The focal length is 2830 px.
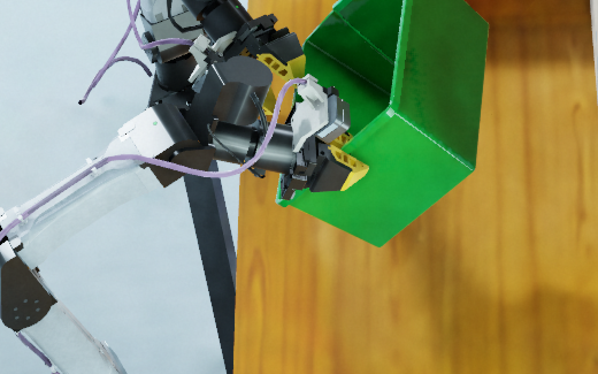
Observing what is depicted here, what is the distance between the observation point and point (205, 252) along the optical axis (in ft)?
13.94

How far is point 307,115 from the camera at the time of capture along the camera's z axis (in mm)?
3270

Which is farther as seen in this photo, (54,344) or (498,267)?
(498,267)

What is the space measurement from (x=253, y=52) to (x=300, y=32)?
53.2cm

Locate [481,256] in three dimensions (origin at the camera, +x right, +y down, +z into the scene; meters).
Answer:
(0.240, 0.091, 3.728)

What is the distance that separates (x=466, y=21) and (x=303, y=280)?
0.45 m

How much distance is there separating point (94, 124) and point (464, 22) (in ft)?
5.84

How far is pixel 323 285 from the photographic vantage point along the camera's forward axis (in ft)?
12.21

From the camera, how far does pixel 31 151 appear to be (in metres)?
5.15

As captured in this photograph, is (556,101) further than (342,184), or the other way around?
(556,101)

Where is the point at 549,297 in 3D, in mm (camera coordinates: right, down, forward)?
(325, 143, 3672)

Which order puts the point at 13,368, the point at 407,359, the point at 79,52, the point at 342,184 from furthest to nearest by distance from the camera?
the point at 79,52 → the point at 13,368 → the point at 407,359 → the point at 342,184

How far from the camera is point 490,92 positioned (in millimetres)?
3913

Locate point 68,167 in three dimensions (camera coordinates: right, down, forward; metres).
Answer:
(-0.416, -0.035, 5.117)

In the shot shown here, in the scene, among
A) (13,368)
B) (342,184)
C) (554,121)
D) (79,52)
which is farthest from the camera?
(79,52)

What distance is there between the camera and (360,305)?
3.69 metres

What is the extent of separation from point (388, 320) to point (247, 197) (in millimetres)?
292

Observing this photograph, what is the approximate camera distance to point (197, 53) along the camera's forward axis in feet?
11.37

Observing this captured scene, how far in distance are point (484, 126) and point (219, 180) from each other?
0.48m

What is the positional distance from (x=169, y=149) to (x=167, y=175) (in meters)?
0.04

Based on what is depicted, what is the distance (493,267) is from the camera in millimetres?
3713

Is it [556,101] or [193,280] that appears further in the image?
[193,280]

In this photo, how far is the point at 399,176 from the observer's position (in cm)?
335.3
